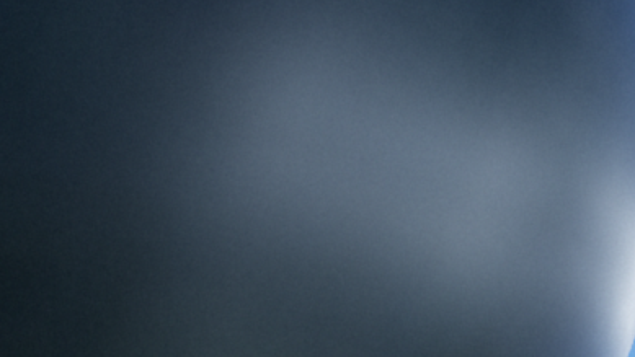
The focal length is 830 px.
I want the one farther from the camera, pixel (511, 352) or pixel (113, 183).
Checking pixel (511, 352) against pixel (113, 183), the farther from the camera turns out to be pixel (511, 352).
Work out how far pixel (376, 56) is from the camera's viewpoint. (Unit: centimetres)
In camera coordinates, pixel (376, 56) has a depth of 6.2 cm.
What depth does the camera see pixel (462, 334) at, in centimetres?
The depth of pixel (462, 334) is 7.2 cm.
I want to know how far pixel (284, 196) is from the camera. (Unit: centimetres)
In camera coordinates, pixel (284, 196) has a depth of 5.9 cm.
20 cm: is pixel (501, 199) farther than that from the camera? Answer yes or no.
No.
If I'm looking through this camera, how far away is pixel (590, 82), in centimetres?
In camera coordinates, pixel (590, 82) has a depth of 7.9 cm.
